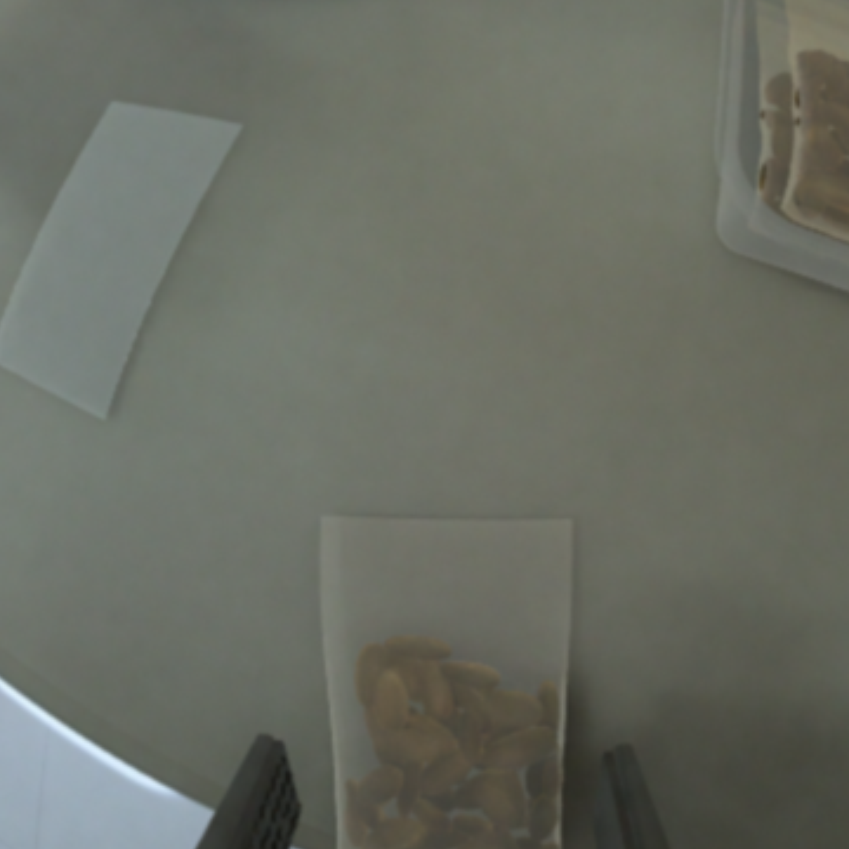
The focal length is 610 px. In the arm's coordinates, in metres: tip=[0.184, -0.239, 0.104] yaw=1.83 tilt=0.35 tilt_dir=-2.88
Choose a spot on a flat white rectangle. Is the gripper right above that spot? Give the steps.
Flat white rectangle: at (114, 194)
Spot straight below the gripper: (445, 772)
Gap right in the picture ≈ -0.107 m
Gap up in the picture ≈ 0.155 m
Picture right, in the arm's axes = (cos(yaw), sin(yaw)) = (cos(1.83), sin(1.83)) = (-0.256, 0.967)
Picture up, in the arm's axes = (-sin(yaw), cos(yaw)) = (-0.967, -0.256)
Move = gap right × picture right + gap up × picture up = -0.107 × (-0.256, 0.967) + 0.155 × (-0.967, -0.256) = (-0.122, -0.143) m
New position = tip + move = (0.184, -0.239) + (-0.122, -0.143) = (0.062, -0.382) m
Distance to move = √((-0.122)² + (-0.143)²) = 0.188 m
Lined up (within 0.02 m)? 0.188 ≥ 0.02, so no
